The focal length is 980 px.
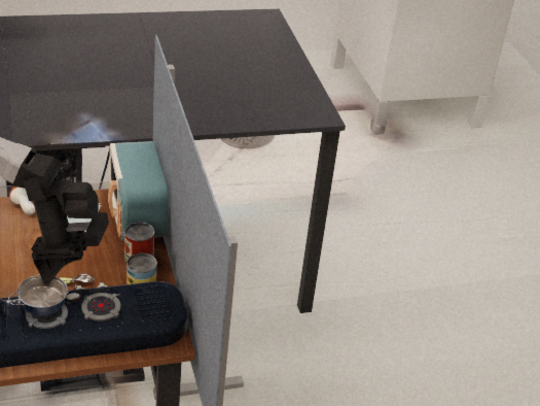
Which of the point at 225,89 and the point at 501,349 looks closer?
the point at 225,89

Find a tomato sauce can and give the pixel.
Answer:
(140,232)

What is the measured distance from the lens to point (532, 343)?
3138 millimetres

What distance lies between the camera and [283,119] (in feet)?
8.89

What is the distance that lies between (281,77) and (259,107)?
0.19m

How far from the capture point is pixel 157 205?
2245 millimetres

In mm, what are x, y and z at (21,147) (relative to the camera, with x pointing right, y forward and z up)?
(-482, 1908, 107)

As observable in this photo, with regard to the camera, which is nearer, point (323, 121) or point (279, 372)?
point (323, 121)

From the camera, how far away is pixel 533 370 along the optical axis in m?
3.04

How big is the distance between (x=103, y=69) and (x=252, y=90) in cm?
43.5

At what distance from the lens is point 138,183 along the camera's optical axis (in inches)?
88.17

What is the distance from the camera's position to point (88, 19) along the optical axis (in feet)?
10.07

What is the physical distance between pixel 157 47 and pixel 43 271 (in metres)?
0.57

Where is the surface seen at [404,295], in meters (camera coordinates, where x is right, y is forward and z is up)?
(0.452, 3.269, -0.309)

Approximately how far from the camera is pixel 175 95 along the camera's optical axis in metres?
2.06

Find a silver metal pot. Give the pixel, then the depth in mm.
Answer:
(31, 289), 2050 mm

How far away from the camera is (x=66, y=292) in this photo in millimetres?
2022

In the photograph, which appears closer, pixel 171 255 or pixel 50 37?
pixel 171 255

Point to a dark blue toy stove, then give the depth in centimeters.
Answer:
(166, 320), 205.0 centimeters

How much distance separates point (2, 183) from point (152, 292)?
5.321 ft
